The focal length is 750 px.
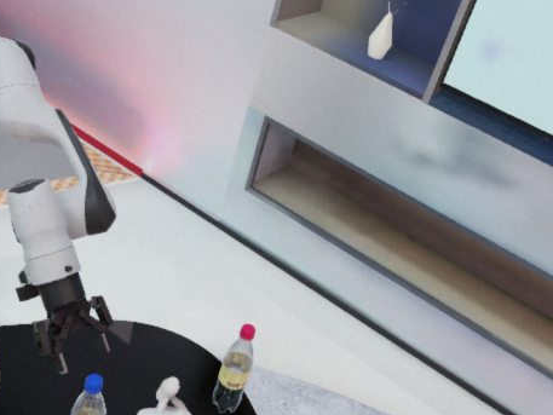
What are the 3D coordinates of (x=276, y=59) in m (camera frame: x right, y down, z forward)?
(0.000, -0.491, 2.498)

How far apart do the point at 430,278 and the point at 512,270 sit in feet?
0.938

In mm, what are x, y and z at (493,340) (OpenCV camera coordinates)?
(684, 420, 2376)

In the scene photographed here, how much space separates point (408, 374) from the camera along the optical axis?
2.492 metres

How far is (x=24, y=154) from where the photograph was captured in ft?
9.807

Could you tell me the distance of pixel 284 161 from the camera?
115.43 inches

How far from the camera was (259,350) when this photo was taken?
240.5 centimetres

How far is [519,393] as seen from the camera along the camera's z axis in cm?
238.5

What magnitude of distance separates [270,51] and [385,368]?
3.677ft

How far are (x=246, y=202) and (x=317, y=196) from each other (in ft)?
0.889

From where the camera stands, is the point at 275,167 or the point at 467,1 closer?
the point at 467,1

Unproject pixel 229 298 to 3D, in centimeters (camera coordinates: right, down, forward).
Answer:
(-16.3, 31.3, 257.9)

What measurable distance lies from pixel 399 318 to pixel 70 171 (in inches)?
55.50

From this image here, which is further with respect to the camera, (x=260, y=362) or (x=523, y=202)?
(x=260, y=362)

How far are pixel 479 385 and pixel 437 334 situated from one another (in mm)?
210

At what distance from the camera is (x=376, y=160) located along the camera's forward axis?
240.4 cm

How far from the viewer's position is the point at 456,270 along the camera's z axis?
2.642 m

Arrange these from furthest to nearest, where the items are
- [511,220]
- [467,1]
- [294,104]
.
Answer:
[294,104], [511,220], [467,1]

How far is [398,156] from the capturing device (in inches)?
92.74

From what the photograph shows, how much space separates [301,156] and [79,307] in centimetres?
169.1

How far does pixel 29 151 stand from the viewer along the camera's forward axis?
9.884 feet

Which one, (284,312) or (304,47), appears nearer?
(304,47)

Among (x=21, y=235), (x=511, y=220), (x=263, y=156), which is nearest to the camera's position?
(x=21, y=235)
